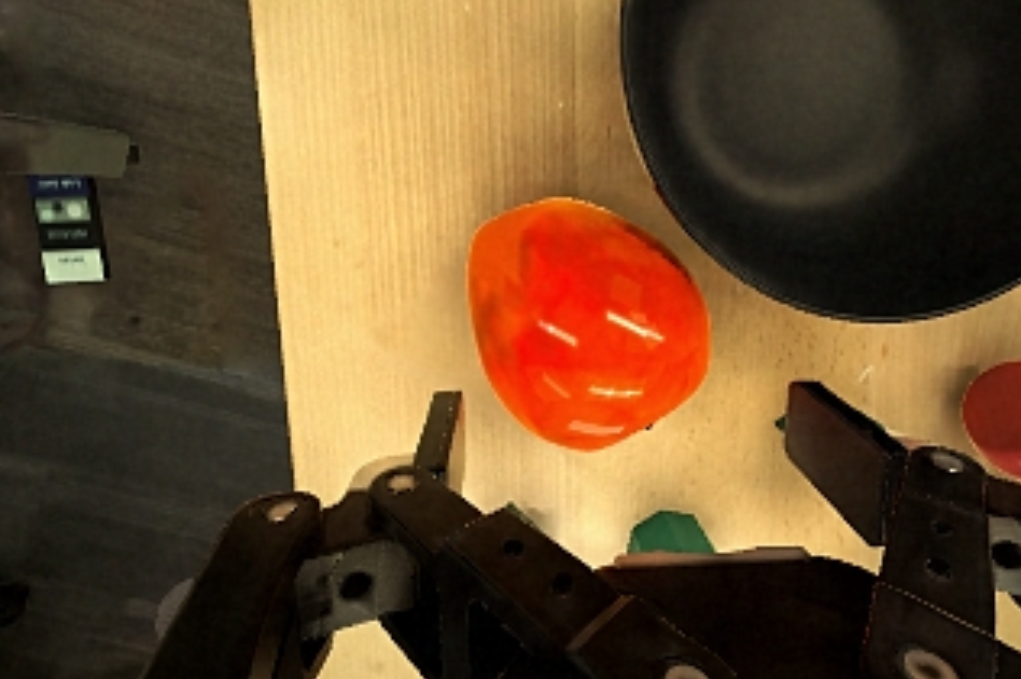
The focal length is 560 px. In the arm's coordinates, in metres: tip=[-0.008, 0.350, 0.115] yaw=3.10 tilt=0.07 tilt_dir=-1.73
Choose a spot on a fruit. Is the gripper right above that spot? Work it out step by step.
Fruit: pixel (612, 302)
Spot straight below the gripper: (578, 332)
Offset right in the picture ≈ 0.000 m
Offset up in the picture ≈ 0.028 m
Picture right, in the arm's axes = (cos(yaw), sin(yaw)) = (cos(3.10), sin(3.10)) = (-0.999, 0.042)
Picture up, in the arm's axes = (-sin(yaw), cos(yaw)) = (-0.042, -0.999)
Move = offset right * picture right + offset up * picture up = 0.000 * (-0.999, 0.042) + 0.028 * (-0.042, -0.999) = (-0.001, -0.028) m
Target = tip + move = (-0.008, 0.350) + (-0.001, -0.028) = (-0.009, 0.322) m
Length of the move = sqrt((-0.001)^2 + (-0.028)^2) = 0.028 m
Lined up (within 0.02 m)? 0.028 >= 0.02, so no
